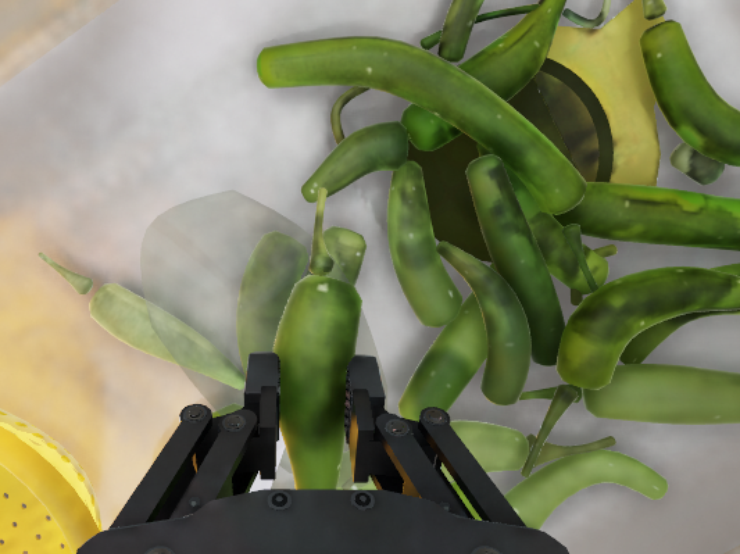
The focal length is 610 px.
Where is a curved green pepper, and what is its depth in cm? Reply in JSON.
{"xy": [583, 467], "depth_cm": 24.3}
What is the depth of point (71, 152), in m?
0.251
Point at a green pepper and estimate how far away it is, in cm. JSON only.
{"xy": [313, 399], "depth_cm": 16.1}
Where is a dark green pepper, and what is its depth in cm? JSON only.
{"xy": [518, 258], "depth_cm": 22.3}
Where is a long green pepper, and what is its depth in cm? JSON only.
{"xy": [375, 65], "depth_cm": 22.1}
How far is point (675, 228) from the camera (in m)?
0.230
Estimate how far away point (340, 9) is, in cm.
24.3
